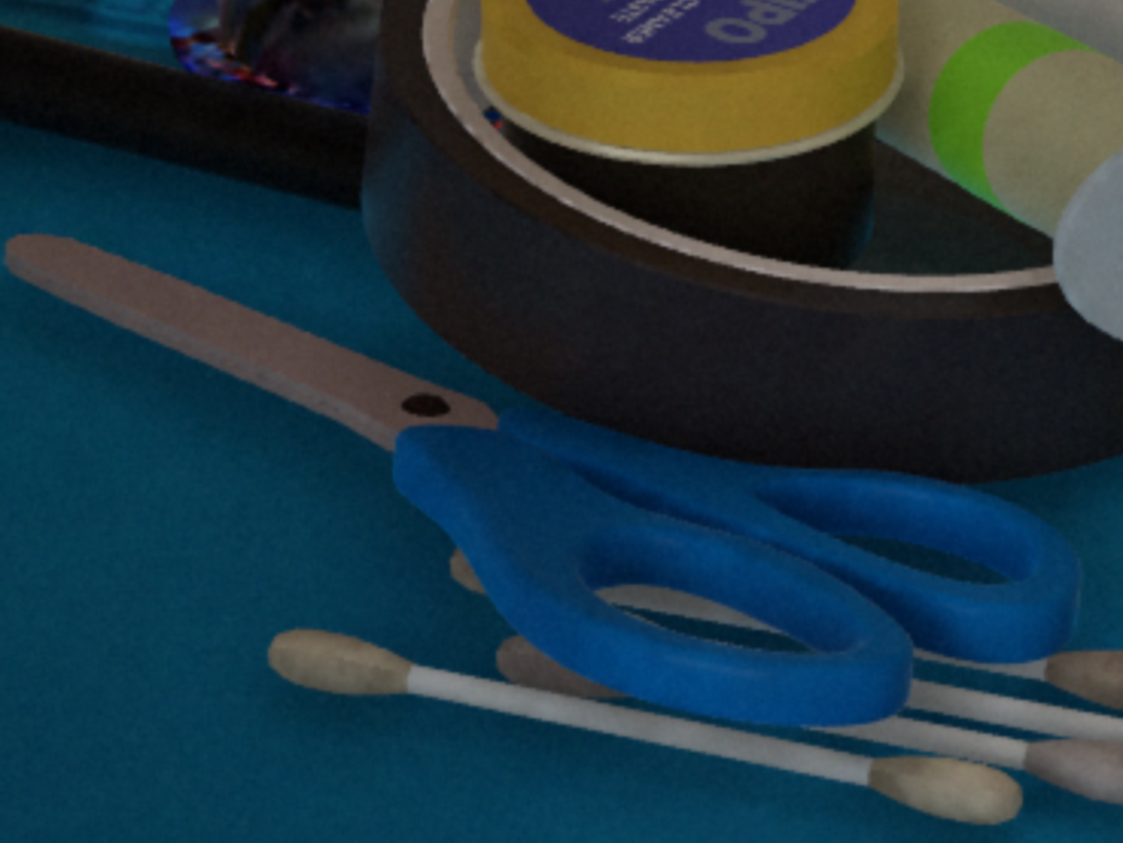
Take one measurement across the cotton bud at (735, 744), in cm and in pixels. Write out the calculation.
True size ≈ 7.1 cm
Opposite edges: (268, 650), (1022, 802)
Apparent size = √((1022 − 268)² + (802 − 650)²) = 769 px
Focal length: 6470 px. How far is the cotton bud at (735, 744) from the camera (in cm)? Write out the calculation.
Distance from the camera = focal length × true size / apparent size = 6470 × 7.1 / 769 = 59.7 cm
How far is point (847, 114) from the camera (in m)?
0.627
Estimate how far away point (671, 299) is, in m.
0.610
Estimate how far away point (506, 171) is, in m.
0.621
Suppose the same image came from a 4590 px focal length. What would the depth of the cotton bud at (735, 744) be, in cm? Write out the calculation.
Distance from the camera = focal length × true size / apparent size = 4590 × 7.1 / 769 = 42.4 cm
